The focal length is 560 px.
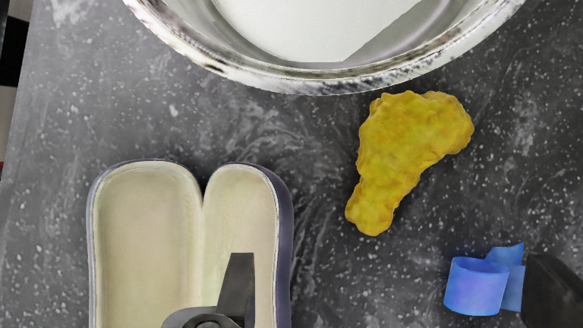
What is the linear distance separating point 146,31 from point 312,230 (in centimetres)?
13.8

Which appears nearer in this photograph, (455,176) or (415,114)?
(415,114)

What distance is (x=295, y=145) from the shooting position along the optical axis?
29.6cm

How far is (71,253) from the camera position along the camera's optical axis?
0.311m

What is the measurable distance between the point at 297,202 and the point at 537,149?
0.125 m

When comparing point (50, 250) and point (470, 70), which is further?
point (50, 250)

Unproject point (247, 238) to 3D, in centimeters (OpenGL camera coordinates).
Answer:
(-2.3, -3.8, -28.6)

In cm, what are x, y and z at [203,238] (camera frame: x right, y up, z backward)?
(-4.6, -3.9, -29.5)

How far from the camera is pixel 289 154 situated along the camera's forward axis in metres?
0.296

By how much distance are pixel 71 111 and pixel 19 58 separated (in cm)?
36.5

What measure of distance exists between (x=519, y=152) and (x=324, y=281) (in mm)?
120

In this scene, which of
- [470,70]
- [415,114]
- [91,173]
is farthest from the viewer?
[91,173]

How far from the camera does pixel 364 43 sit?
0.938 ft

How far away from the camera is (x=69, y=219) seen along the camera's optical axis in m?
0.310

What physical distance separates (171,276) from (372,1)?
0.177 meters

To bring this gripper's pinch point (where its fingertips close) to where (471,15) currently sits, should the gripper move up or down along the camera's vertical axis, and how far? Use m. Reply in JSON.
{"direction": "up", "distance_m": 0.084}

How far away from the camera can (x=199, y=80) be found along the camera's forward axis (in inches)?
11.75

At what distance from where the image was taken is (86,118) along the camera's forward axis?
30.6cm

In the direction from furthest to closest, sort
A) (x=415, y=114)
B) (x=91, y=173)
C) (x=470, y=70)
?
(x=91, y=173)
(x=470, y=70)
(x=415, y=114)

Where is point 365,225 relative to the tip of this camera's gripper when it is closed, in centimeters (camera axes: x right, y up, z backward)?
(0.9, 0.1, -10.7)

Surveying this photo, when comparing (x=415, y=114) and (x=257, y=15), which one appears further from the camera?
(x=257, y=15)

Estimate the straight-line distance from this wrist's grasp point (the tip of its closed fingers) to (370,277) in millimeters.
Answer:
130

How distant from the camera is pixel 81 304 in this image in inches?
12.31

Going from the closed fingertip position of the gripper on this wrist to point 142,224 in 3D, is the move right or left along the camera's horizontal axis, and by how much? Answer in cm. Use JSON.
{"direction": "left", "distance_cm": 10.4}

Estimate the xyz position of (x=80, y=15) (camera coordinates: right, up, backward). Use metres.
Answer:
(-0.114, 0.080, -0.302)

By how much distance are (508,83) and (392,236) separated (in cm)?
9.8

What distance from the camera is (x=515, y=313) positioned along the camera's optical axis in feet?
0.954
